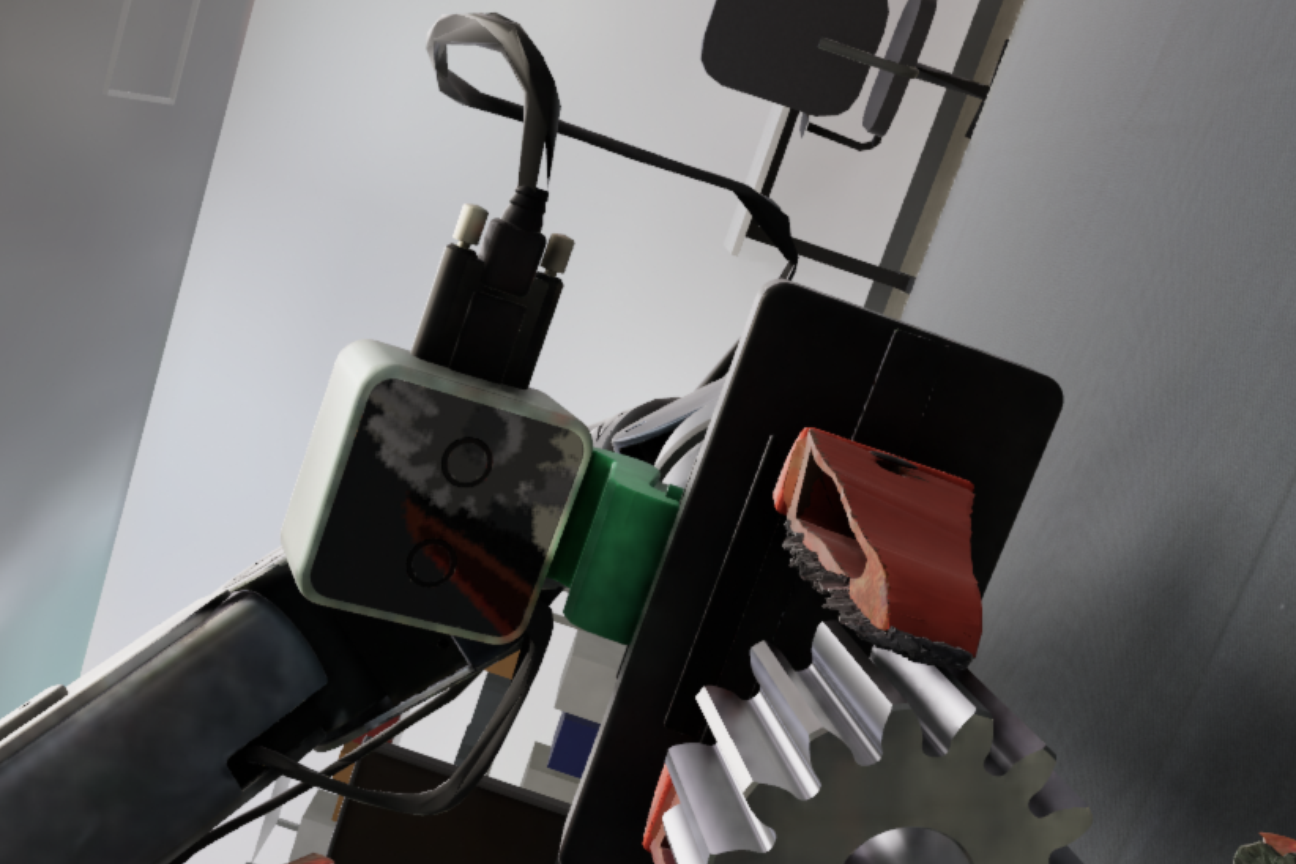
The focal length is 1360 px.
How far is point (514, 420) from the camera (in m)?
0.224
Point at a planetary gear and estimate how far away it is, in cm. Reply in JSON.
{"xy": [878, 778], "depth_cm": 13.7}
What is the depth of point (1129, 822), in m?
0.366
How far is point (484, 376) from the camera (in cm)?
23.4
